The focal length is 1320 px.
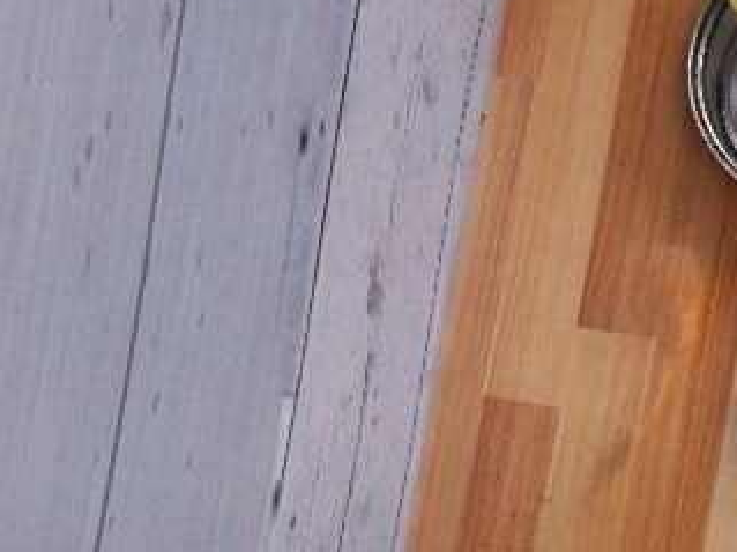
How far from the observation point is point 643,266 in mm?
471

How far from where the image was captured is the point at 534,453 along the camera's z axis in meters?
0.47

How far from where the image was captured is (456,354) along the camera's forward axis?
0.49 metres

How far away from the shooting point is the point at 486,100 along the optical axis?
0.50 m

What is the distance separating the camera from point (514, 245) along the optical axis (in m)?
0.49

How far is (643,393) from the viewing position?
0.46 m
